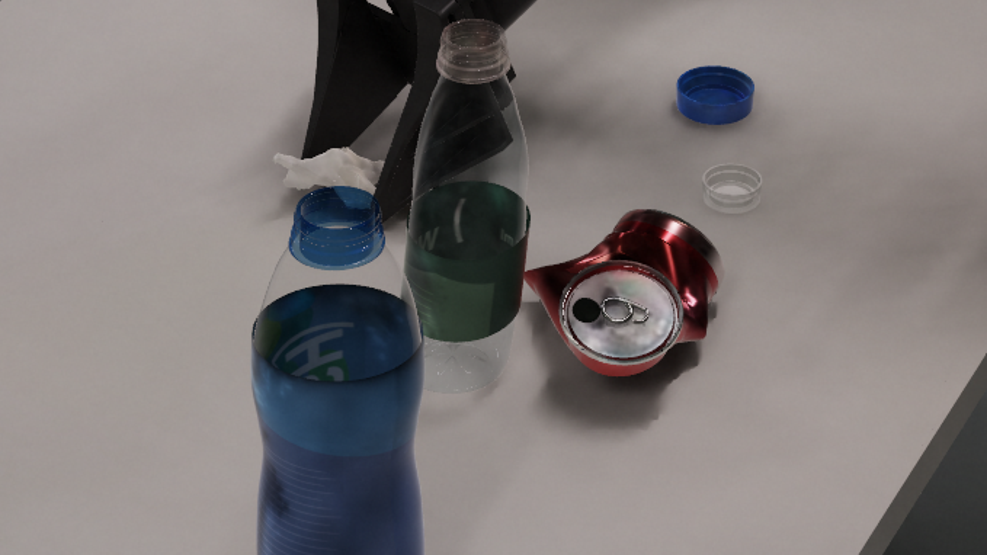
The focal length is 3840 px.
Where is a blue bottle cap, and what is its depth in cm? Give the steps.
Location: (727, 84)
Edge pixels: (675, 95), (754, 95)
Size in the image = 754 - 675 = 79 px
Actual size ≈ 4.1 cm
Distance = focal length * actual size / size in the image = 3840 * 4.1 / 79 = 199.3 cm
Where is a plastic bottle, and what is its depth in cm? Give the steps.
Location: (310, 401)
Edge pixels: (250, 370), (424, 370)
Size in the image = 424 - 250 = 174 px
Actual size ≈ 7.2 cm
Distance = focal length * actual size / size in the image = 3840 * 7.2 / 174 = 158.9 cm
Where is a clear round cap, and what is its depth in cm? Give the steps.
Location: (723, 193)
Edge pixels: (702, 188), (761, 188)
Size in the image = 761 - 702 = 59 px
Actual size ≈ 3.0 cm
Distance = focal length * actual size / size in the image = 3840 * 3.0 / 59 = 195.3 cm
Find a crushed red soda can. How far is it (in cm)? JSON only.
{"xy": [634, 289], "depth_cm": 179.6}
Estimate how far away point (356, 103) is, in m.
1.967
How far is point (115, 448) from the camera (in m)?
1.776
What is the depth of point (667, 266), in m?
1.832
